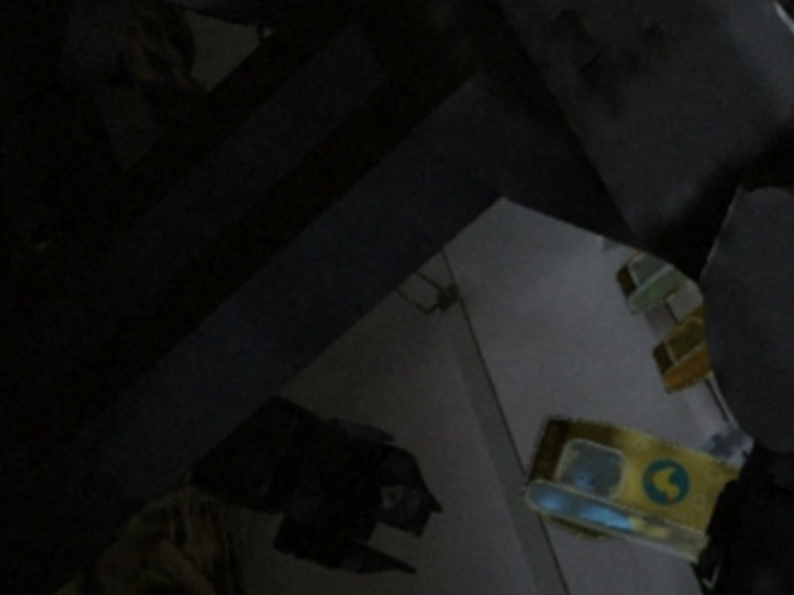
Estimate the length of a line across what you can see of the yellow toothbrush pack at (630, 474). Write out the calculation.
True size ≈ 8.4 cm
Opposite edges: (610, 539), (644, 434)
Apparent size = √((644 − 610)² + (539 − 434)²) = 110 px
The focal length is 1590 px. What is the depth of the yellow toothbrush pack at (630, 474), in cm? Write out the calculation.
Distance from the camera = focal length × true size ÷ apparent size = 1590 × 8.4 ÷ 110 = 121.4 cm
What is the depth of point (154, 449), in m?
0.831
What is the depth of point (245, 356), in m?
0.806
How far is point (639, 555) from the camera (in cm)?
163.4
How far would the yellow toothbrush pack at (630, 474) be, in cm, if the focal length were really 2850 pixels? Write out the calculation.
Distance from the camera = focal length × true size ÷ apparent size = 2850 × 8.4 ÷ 110 = 217.6 cm
